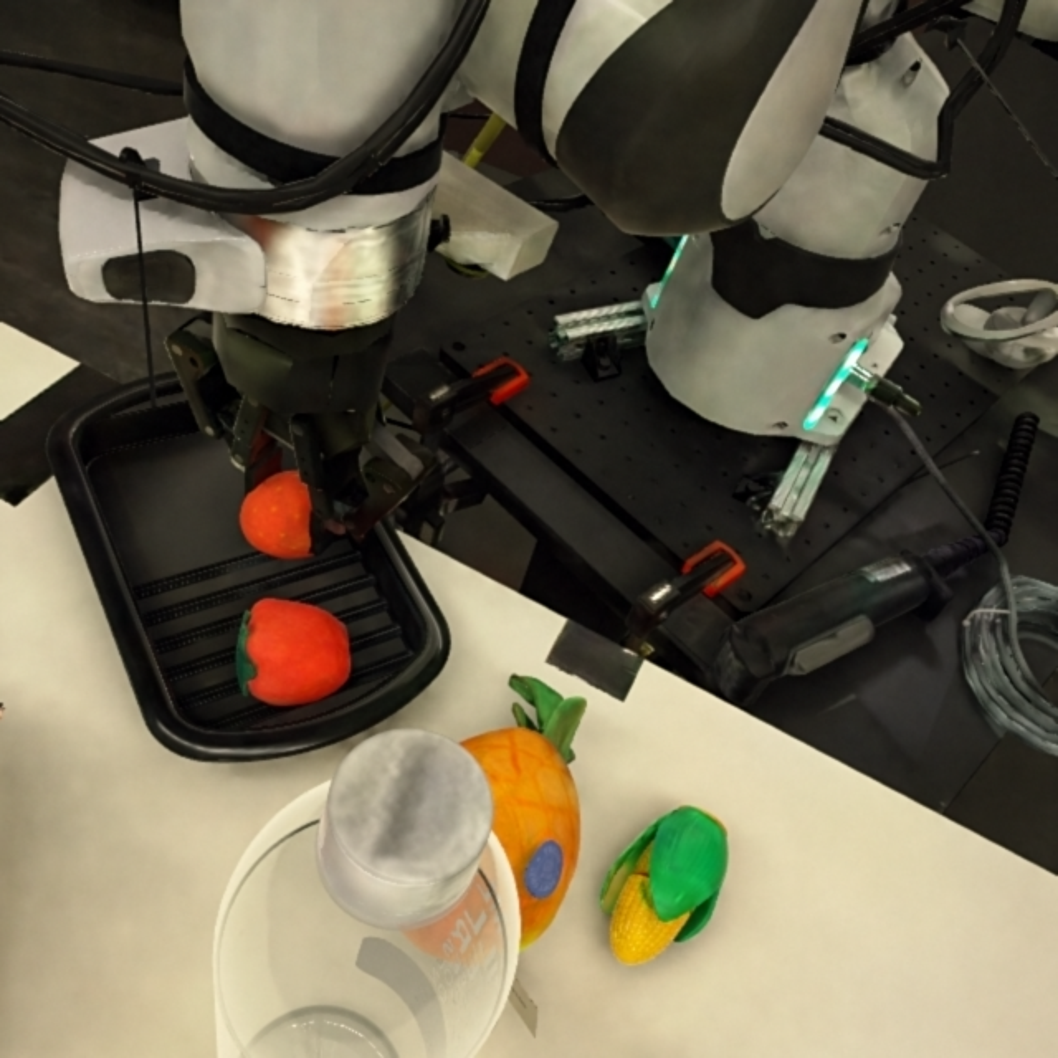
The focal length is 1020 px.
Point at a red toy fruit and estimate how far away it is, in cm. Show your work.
Location: (273, 529)
Edges: (272, 476), (278, 556)
Size in the image = √((278 − 272)² + (556 − 476)²) = 80 px
True size ≈ 4.1 cm
Distance = focal length × true size ÷ size in the image = 1020 × 4.1 ÷ 80 = 52.3 cm
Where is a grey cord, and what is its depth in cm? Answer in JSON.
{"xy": [924, 458], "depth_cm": 75.6}
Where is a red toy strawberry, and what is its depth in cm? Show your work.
Location: (276, 643)
Edges: (236, 652), (348, 652)
Size in the image = 348 − 236 = 112 px
True size ≈ 5.3 cm
Distance = focal length × true size ÷ size in the image = 1020 × 5.3 ÷ 112 = 48.3 cm
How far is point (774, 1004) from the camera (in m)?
0.48
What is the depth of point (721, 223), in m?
0.34
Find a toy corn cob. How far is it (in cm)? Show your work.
Location: (667, 868)
Edges: (610, 943), (725, 827)
Size in the image = √((725 − 610)² + (943 − 827)²) = 163 px
True size ≈ 7.7 cm
Distance = focal length × true size ÷ size in the image = 1020 × 7.7 ÷ 163 = 48.2 cm
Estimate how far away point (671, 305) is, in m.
0.73
